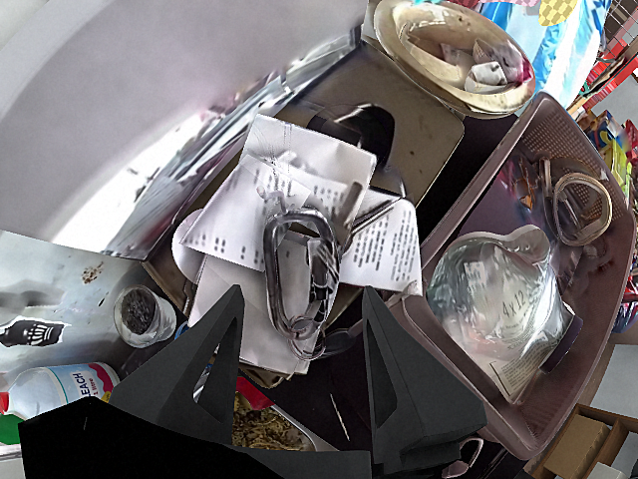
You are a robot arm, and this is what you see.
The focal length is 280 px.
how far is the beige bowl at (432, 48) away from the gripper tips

I estimate 326 mm.

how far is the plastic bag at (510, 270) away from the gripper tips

I estimate 169 mm.

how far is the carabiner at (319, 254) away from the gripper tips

I estimate 25 mm.

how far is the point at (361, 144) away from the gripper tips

I estimate 122 mm.

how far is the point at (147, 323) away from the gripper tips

I estimate 323 mm.

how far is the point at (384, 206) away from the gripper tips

I estimate 76 mm.

